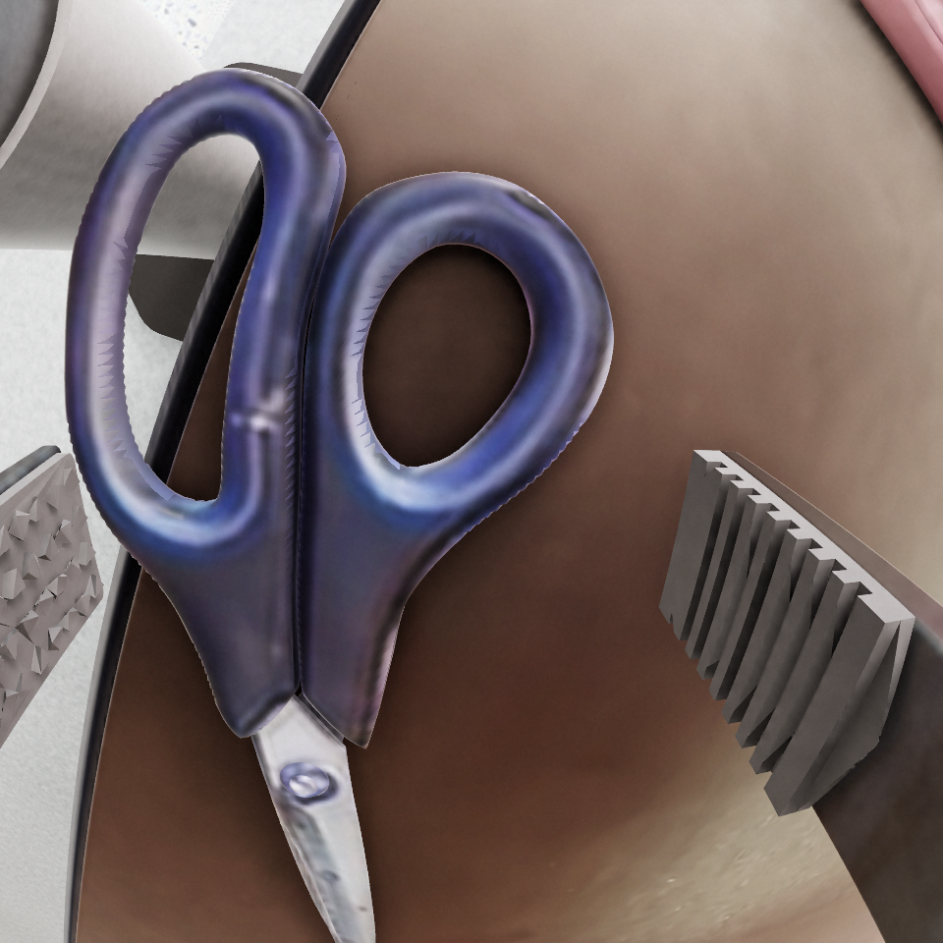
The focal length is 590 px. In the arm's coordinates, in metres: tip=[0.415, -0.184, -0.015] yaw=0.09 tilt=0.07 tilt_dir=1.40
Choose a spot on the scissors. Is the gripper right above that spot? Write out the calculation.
Scissors: pixel (247, 546)
Where the gripper would land: (384, 502)
Gap right in the image ≈ -0.021 m
Gap up in the image ≈ -0.007 m
Image right, in the arm's axes = (cos(yaw), sin(yaw)) = (cos(0.09), sin(0.09)) = (0.996, 0.090)
Image up, in the arm's axes = (-sin(yaw), cos(yaw)) = (-0.090, 0.996)
Move = gap right × image right + gap up × image up = -0.021 × (0.996, 0.090) + (-0.007) × (-0.090, 0.996) = (-0.020, -0.009) m
Goal = tip + move = (0.415, -0.184) + (-0.020, -0.009) = (0.395, -0.193) m
Distance to move = √((-0.020)² + (-0.009)²) = 0.022 m
Lined up (within 0.02 m)? 0.022 ≥ 0.02, so no
